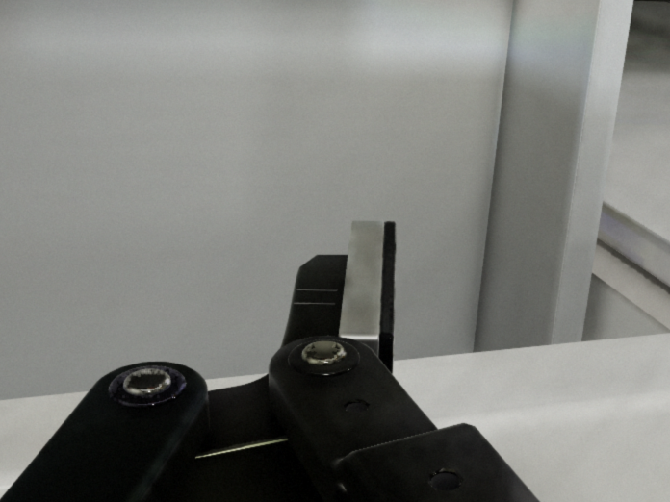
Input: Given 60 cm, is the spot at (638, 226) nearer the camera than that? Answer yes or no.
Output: Yes.
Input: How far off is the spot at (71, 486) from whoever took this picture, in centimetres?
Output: 9.7
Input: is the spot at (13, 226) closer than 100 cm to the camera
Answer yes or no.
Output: Yes.
